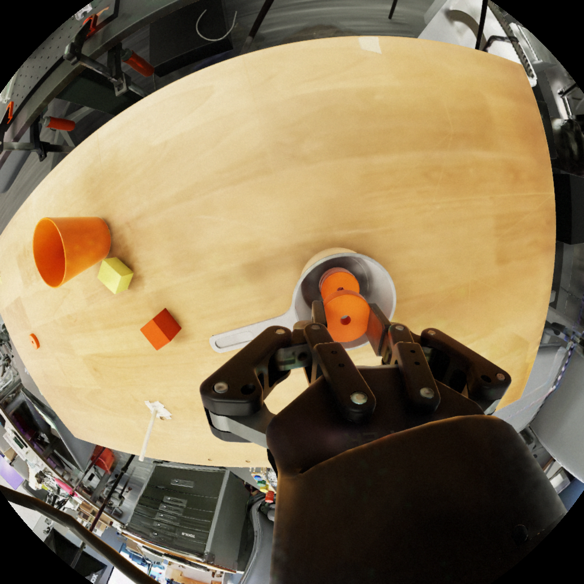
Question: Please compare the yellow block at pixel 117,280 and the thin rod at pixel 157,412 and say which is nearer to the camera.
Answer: The yellow block.

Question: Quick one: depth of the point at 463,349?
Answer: 10.0 cm.

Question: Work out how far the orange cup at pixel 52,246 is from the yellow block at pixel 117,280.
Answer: 10.7 cm.

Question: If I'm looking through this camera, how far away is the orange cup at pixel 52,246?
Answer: 18.7 cm.

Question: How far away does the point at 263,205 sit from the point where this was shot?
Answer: 22.3 cm.

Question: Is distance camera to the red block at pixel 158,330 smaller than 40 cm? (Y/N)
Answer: Y.

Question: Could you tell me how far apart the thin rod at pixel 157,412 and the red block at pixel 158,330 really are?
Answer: 19.5 cm.

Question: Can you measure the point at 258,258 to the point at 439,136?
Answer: 23.6 cm.

